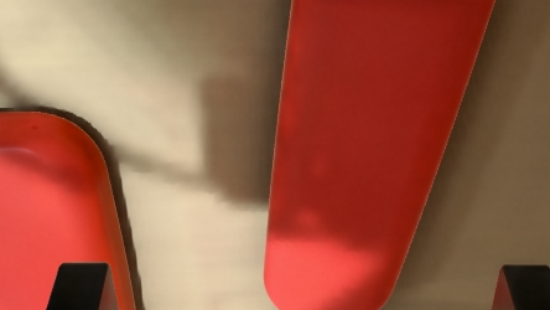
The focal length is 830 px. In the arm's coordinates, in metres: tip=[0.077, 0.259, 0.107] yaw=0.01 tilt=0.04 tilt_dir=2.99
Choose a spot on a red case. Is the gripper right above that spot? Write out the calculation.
Red case: at (425, 9)
Where the gripper would land: (309, 83)
Gap right in the image ≈ 0.024 m
Gap up in the image ≈ 0.019 m
Image right, in the arm's axes = (cos(yaw), sin(yaw)) = (cos(0.01), sin(0.01)) = (1.000, 0.010)
Image up, in the arm's axes = (-sin(yaw), cos(yaw)) = (-0.010, 1.000)
Move = gap right × image right + gap up × image up = 0.024 × (1.000, 0.010) + 0.019 × (-0.010, 1.000) = (0.024, 0.019) m
Goal = tip + move = (0.077, 0.259) + (0.024, 0.019) = (0.101, 0.278) m
Distance to move = √(0.024² + 0.019²) = 0.031 m
Lined up (within 0.02 m)? 0.031 ≥ 0.02, so no
